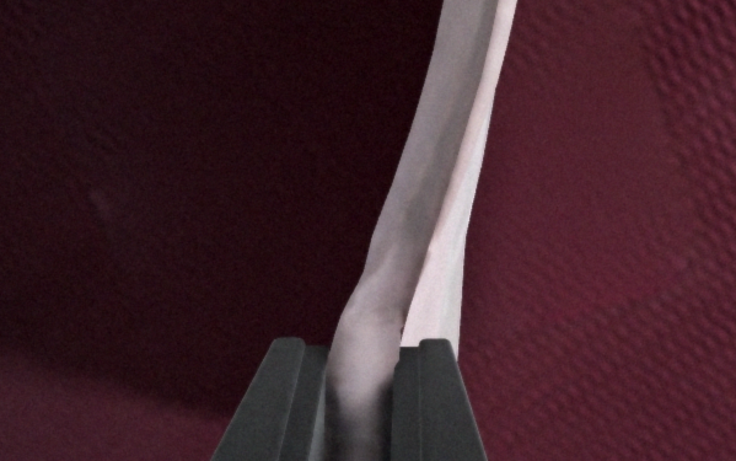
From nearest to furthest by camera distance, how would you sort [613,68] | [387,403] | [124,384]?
[387,403] < [613,68] < [124,384]

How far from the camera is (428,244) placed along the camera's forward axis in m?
0.166

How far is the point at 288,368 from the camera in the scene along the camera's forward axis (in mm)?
158

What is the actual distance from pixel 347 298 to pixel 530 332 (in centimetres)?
4.3

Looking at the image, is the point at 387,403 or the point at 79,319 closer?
the point at 387,403

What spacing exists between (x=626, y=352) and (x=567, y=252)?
0.091ft

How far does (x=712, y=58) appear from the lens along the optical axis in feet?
0.942

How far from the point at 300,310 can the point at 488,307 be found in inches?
1.69

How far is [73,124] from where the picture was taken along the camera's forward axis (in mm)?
296

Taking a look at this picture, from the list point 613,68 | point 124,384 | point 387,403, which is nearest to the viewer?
point 387,403

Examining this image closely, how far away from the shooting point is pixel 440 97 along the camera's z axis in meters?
0.178

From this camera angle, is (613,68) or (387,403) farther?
(613,68)

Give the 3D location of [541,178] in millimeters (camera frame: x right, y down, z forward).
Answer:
(39, -11, 295)

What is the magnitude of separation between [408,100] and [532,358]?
0.066m

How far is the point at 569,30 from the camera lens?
11.29 inches

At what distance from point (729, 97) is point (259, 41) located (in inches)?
4.05

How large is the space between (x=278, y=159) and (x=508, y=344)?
0.067 meters

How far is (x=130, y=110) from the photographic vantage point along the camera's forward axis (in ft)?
0.967

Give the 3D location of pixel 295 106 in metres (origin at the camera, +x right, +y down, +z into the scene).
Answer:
(-0.016, -0.027, 0.293)

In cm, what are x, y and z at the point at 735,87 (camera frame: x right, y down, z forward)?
(8.0, -3.1, 28.8)

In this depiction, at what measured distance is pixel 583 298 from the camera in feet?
0.987

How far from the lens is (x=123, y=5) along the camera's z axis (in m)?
0.289
